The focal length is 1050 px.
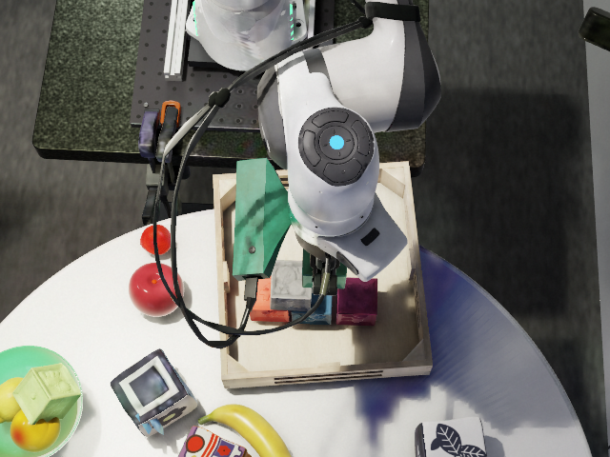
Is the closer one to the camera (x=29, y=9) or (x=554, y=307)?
(x=554, y=307)

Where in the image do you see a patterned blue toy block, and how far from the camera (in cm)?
(157, 380), 134.7 cm

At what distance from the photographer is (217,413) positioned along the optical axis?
54.55 inches

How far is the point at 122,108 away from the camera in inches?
64.08

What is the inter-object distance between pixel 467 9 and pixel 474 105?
297mm

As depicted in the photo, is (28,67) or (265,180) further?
(28,67)

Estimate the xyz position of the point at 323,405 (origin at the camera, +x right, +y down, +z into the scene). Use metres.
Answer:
(0.025, 0.238, 1.413)

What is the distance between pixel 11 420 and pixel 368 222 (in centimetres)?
60.1

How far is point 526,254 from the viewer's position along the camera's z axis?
262.5cm

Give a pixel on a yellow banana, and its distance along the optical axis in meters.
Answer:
(240,424), 1.370 meters

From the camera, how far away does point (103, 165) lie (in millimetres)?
2725

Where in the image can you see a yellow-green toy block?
(37, 395)

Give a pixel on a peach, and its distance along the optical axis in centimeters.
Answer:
(36, 435), 134.2 centimeters

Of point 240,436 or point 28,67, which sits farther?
point 28,67

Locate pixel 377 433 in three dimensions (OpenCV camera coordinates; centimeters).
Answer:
(9.7, 27.4, 139.8)

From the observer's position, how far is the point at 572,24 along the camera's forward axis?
287.4 centimetres

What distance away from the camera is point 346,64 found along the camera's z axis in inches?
39.55

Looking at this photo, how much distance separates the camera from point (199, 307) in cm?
146.7

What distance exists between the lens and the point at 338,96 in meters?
1.000

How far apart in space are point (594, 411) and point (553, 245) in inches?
16.79

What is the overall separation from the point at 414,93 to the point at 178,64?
0.680 m
